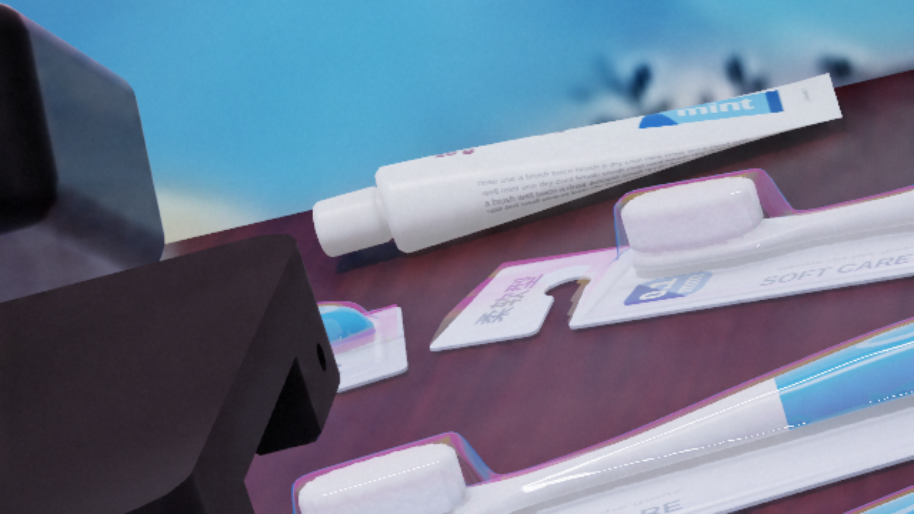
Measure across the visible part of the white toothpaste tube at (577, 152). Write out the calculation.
True size ~ 9.6 cm
Edge pixels: (385, 213), (829, 74)
Size in pixels = sqrt((829 - 385)**2 + (213 - 74)**2) = 465 px
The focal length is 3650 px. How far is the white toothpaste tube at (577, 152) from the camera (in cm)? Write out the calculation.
Distance from the camera = focal length * true size / size in pixels = 3650 * 9.6 / 465 = 75.4 cm
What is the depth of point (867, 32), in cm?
75.3
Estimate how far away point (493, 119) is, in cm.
77.9
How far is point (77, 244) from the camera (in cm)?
36.6
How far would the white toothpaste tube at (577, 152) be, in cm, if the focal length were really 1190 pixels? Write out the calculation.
Distance from the camera = focal length * true size / size in pixels = 1190 * 9.6 / 465 = 24.6 cm
